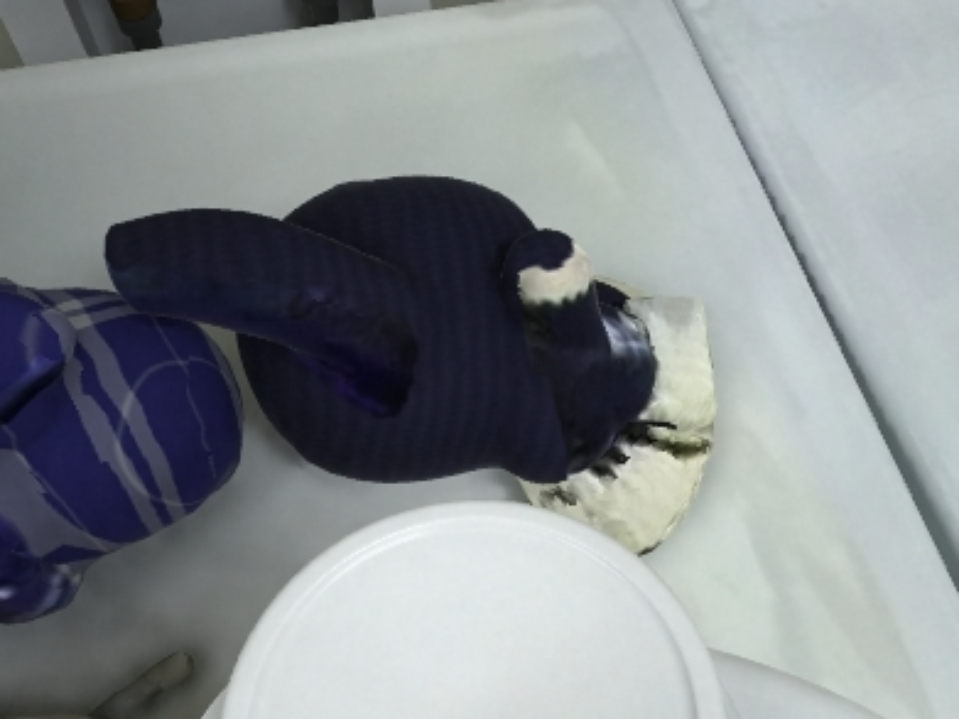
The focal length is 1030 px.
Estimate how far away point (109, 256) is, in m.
0.343
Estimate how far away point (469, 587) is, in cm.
10.0
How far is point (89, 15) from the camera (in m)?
0.760
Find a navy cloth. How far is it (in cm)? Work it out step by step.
Location: (474, 379)
Edge pixels: (105, 248), (716, 412)
Apparent size = √((716 - 105)² + (412 - 248)²) = 633 px
Actual size ≈ 24.3 cm
Distance = focal length · actual size / apparent size = 1030 · 24.3 / 633 = 39.5 cm
